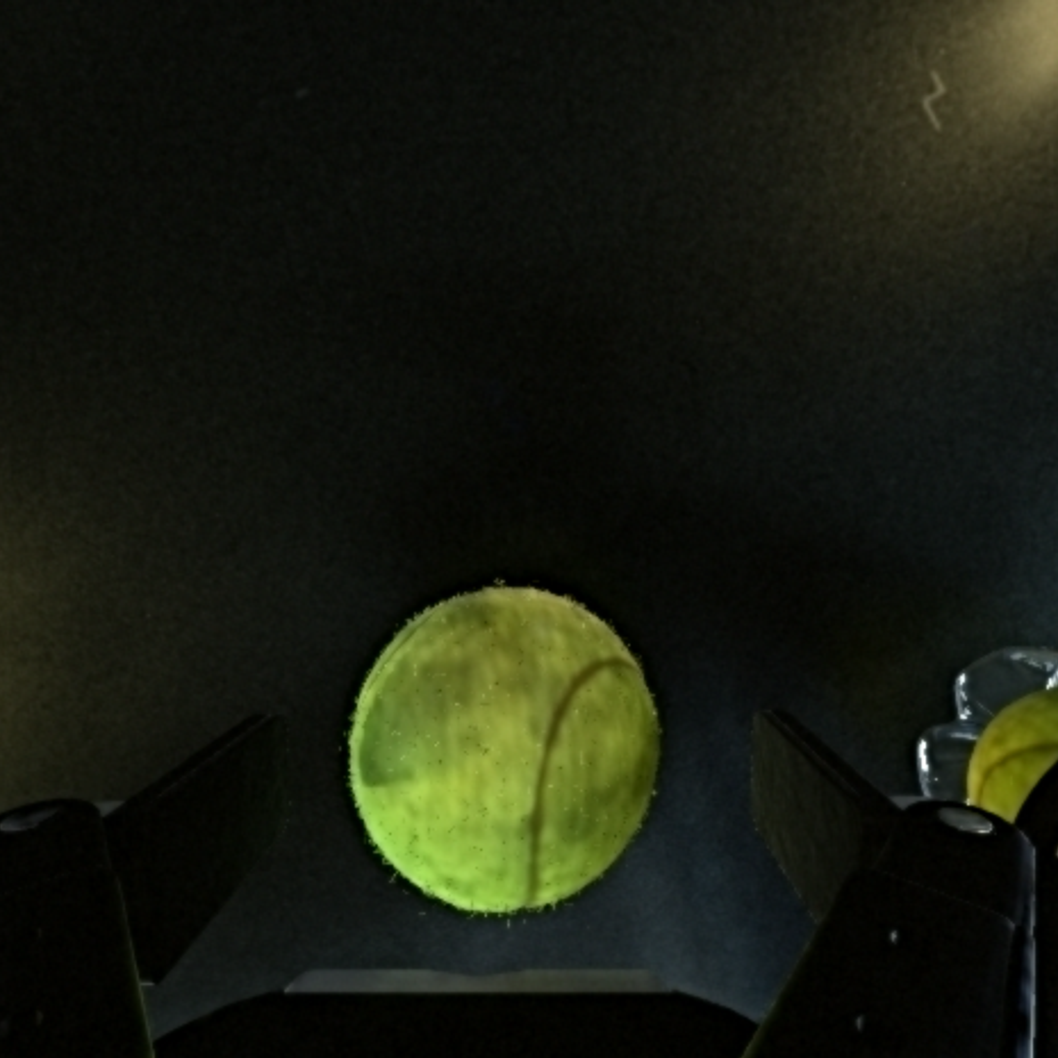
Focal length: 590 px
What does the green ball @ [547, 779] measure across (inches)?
2.4 inches.

